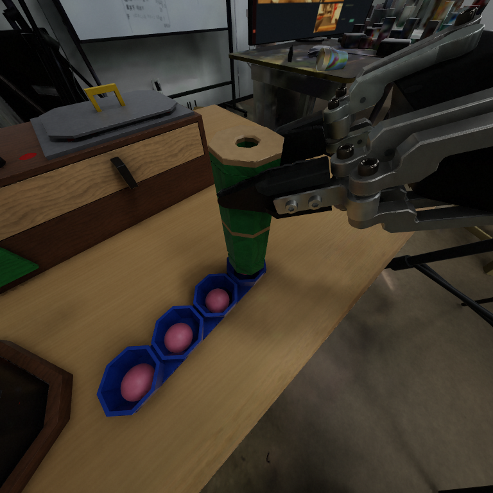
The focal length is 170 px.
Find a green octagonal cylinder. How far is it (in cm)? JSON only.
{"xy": [232, 150], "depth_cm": 8.4}
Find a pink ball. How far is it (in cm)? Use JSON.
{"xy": [176, 336], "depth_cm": 15.6}
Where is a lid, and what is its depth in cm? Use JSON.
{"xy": [137, 104], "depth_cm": 23.7}
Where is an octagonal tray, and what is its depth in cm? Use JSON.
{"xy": [56, 387], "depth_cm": 14.9}
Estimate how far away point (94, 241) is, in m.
0.25
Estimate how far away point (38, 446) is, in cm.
12.9
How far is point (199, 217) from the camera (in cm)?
28.1
